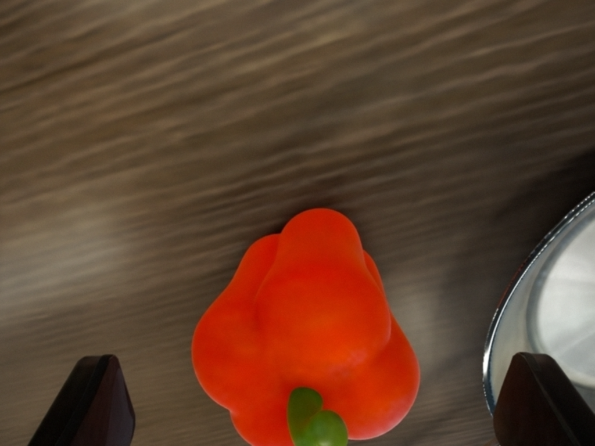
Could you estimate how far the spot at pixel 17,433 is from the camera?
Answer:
About 176 mm from the camera.
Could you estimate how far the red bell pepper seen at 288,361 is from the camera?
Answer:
About 82 mm from the camera.
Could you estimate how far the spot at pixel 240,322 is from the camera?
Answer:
About 86 mm from the camera.
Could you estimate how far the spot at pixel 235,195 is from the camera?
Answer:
About 130 mm from the camera.
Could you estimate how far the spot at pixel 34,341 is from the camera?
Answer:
About 155 mm from the camera.
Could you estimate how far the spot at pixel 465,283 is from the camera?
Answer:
About 143 mm from the camera.
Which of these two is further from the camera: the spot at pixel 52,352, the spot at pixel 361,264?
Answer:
That would be the spot at pixel 52,352.
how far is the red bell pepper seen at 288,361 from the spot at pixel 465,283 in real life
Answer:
~84 mm
